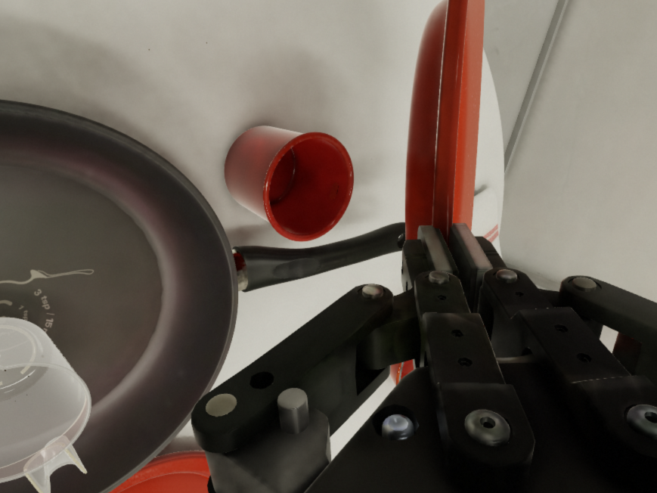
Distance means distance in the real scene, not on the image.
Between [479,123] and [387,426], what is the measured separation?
0.626 m

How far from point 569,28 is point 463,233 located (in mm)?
1022

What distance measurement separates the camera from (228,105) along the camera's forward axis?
403mm

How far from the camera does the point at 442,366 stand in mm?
85

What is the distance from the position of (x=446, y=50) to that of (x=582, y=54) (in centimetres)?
96.7

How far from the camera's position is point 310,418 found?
89 millimetres

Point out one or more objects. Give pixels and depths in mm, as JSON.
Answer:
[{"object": "red mug", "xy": [286, 194], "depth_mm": 465}, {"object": "red plate", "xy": [454, 29], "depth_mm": 151}, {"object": "clear plastic measuring cup", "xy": [41, 433], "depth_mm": 327}]

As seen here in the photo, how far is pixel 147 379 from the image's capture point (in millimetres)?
425

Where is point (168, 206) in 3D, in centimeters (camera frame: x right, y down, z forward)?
(-12.5, -3.1, 37.1)

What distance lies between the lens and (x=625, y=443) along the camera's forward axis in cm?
6.4

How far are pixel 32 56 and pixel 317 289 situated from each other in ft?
1.116

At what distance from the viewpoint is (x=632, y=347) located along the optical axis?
10.5cm

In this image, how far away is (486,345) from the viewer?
0.294ft

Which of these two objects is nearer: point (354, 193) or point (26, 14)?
point (26, 14)

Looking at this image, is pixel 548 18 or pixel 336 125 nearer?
pixel 336 125

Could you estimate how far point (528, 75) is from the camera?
97.2 cm

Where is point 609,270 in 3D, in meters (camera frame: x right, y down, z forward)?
(0.546, 0.047, 0.863)

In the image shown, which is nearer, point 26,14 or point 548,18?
point 26,14
